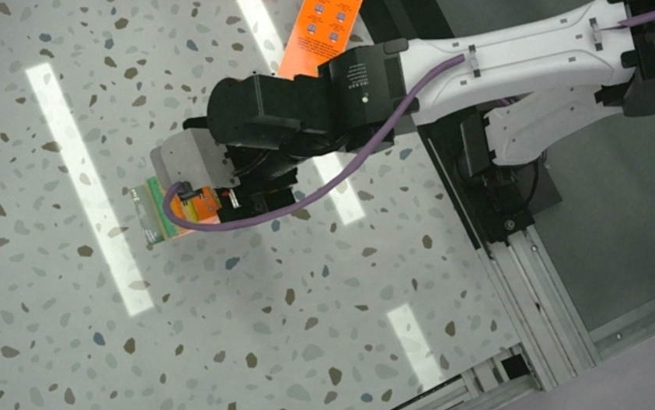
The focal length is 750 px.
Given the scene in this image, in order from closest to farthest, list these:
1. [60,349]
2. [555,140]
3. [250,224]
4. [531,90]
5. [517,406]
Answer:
[250,224] < [531,90] < [555,140] < [60,349] < [517,406]

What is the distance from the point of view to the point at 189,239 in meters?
0.962

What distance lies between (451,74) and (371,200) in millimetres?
409

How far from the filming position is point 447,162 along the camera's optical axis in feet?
3.320

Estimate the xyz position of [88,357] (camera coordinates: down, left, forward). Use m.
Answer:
(0.185, 0.290, 0.915)

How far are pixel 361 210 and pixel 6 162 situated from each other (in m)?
0.457

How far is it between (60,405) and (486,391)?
54.3cm

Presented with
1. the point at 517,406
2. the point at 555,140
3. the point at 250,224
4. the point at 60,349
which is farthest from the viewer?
the point at 517,406

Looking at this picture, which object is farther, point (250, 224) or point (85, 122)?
point (85, 122)

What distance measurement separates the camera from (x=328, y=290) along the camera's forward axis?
0.973 meters

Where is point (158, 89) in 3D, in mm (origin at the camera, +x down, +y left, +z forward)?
(-152, 223, 997)

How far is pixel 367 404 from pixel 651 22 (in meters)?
0.558

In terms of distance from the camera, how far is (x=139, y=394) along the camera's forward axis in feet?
3.001

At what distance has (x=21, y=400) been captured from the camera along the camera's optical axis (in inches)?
35.23

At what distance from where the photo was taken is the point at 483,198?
1002 millimetres

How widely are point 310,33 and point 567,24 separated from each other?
0.435m

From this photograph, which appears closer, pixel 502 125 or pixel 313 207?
pixel 502 125

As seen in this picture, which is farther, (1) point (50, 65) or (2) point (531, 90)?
(1) point (50, 65)

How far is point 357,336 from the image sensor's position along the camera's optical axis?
0.966 meters

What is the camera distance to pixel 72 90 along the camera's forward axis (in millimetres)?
980

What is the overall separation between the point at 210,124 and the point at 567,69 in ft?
0.983

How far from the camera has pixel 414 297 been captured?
0.987m

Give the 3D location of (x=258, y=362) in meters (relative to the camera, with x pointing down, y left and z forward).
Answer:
(0.196, 0.086, 0.942)
